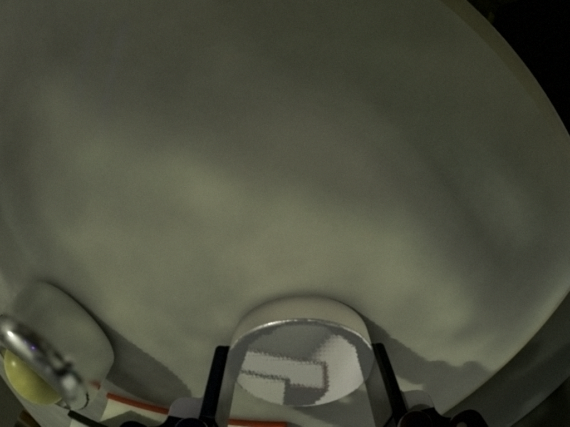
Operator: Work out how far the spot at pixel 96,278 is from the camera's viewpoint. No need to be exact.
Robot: 10 cm
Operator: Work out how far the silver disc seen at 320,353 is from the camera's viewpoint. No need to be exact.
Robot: 9 cm
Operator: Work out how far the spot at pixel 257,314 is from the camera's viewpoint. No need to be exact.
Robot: 10 cm
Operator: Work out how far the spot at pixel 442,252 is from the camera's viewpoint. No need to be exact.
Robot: 10 cm
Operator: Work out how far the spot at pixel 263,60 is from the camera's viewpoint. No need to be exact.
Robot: 7 cm
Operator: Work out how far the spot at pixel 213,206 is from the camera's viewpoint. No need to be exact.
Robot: 9 cm
